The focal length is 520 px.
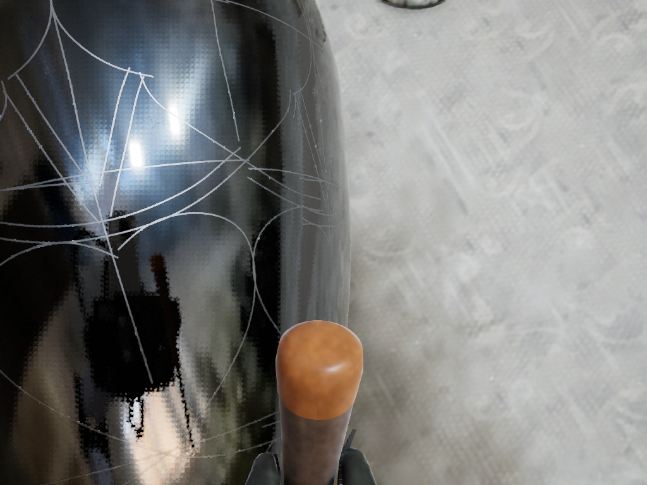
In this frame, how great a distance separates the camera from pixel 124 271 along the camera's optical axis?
5.85 inches

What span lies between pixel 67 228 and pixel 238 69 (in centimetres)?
7.3

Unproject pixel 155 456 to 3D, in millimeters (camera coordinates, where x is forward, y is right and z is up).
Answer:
(158, -51, -66)

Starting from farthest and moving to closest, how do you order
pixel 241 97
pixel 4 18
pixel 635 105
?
pixel 635 105
pixel 241 97
pixel 4 18

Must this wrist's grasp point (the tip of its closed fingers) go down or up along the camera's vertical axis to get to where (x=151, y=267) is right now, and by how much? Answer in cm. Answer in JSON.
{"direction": "up", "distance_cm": 3.6}

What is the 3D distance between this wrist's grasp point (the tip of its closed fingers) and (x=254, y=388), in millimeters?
77

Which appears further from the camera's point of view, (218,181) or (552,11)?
(552,11)

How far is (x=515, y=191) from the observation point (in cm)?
35.9

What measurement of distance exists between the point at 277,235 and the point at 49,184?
70 millimetres

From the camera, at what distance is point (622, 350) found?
0.340 meters

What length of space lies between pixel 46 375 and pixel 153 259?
44 mm

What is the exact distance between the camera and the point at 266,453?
0.312 ft

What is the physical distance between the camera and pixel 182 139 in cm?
15.6

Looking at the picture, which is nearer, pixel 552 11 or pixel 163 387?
pixel 163 387

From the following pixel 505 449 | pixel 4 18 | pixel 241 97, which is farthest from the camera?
pixel 505 449

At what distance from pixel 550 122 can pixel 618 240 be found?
0.094 metres

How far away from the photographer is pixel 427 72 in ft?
1.229

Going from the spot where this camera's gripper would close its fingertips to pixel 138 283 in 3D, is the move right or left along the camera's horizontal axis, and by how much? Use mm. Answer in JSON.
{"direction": "left", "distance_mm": 51}

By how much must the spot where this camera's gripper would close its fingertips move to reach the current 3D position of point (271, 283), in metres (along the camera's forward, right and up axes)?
(0.076, -0.015, 0.030)

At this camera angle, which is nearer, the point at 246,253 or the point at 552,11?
the point at 246,253

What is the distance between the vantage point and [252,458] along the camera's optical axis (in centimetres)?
17.5

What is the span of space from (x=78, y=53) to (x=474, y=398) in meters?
0.299

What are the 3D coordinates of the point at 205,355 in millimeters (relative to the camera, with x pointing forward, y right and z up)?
(161, -37, -35)

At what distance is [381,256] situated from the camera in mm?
355

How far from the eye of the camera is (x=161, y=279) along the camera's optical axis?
153mm

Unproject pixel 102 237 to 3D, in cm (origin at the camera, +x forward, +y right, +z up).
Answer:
(14.6, -6.3, 0.1)
